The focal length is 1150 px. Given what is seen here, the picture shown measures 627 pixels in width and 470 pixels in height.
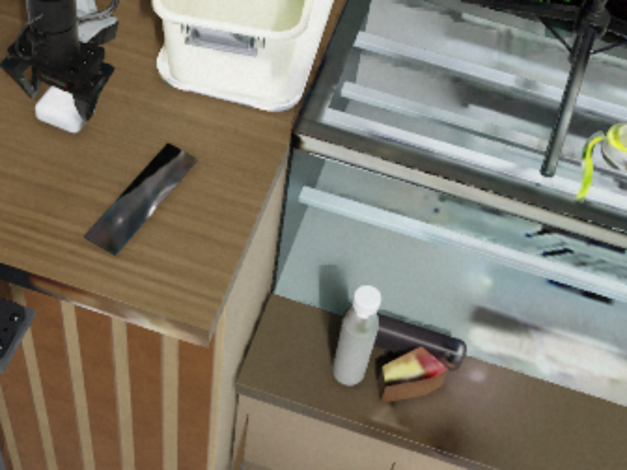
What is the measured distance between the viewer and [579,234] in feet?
4.859

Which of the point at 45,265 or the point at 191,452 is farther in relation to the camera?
the point at 191,452

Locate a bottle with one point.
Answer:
(355, 357)

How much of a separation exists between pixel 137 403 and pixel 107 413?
0.085 meters

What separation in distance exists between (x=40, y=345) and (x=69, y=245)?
0.344 m

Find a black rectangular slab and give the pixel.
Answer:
(165, 170)

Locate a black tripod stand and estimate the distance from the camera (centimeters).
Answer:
[596, 21], 149.0 centimeters

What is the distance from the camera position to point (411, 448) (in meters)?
1.688

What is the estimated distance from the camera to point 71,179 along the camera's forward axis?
1437 mm

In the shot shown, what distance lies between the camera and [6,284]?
1.562 metres

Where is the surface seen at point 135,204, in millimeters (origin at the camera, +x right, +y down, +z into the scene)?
(-221, -38, 1420)

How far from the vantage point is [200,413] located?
1687mm

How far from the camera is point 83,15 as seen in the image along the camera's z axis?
4.644 ft

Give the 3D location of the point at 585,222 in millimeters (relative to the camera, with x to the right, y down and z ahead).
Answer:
(343, -16, 1461)

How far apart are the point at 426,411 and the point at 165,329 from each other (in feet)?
1.646

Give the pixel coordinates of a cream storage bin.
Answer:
[219, 27]

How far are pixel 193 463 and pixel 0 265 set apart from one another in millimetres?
603

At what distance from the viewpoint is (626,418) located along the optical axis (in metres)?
1.727

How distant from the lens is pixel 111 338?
1596 mm
